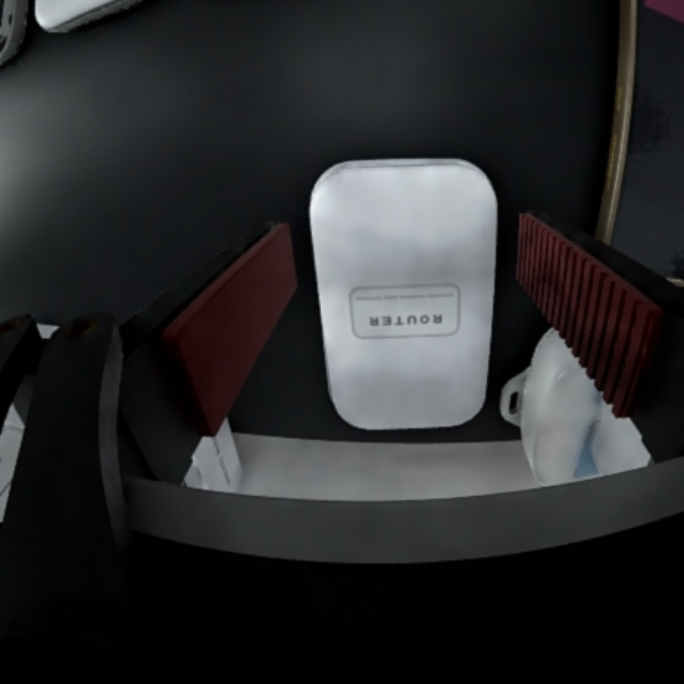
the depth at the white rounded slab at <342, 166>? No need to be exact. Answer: approximately 12 cm
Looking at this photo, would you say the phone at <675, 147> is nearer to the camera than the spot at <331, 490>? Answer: yes
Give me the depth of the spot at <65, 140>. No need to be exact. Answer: approximately 13 cm
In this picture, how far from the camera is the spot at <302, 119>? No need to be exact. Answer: approximately 12 cm
